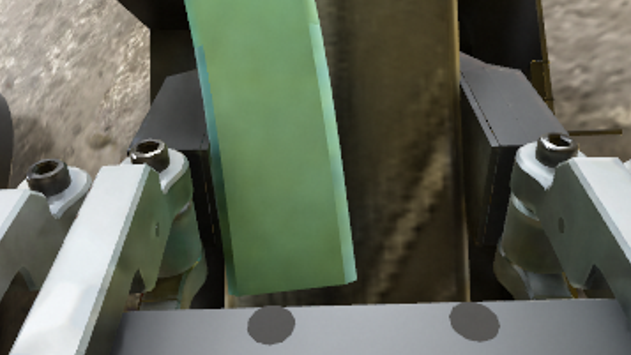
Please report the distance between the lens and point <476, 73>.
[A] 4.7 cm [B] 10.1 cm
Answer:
[B]
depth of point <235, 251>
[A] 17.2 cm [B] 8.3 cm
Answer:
[B]
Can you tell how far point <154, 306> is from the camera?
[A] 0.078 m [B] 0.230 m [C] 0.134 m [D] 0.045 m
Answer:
[A]
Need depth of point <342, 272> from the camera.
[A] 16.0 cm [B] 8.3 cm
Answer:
[B]
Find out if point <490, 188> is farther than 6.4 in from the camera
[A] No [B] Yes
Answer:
[A]
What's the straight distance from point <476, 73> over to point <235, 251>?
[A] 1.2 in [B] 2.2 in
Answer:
[B]
